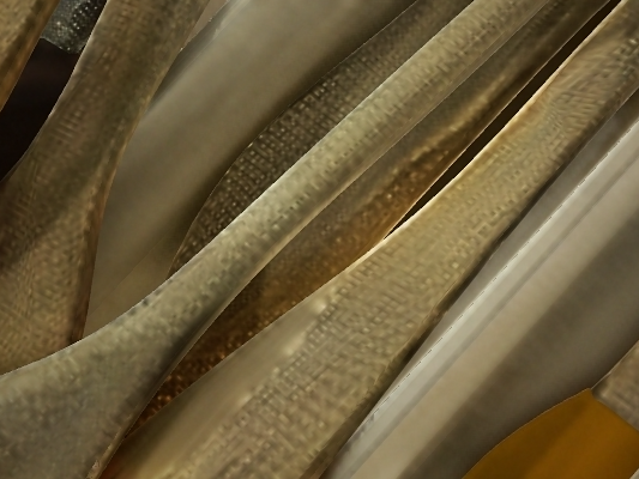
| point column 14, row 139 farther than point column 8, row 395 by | 54 mm |
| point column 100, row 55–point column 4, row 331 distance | 66 mm |
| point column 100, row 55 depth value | 216 mm |
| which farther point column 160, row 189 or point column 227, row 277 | point column 160, row 189 |
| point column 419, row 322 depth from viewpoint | 200 mm |
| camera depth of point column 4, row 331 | 205 mm |
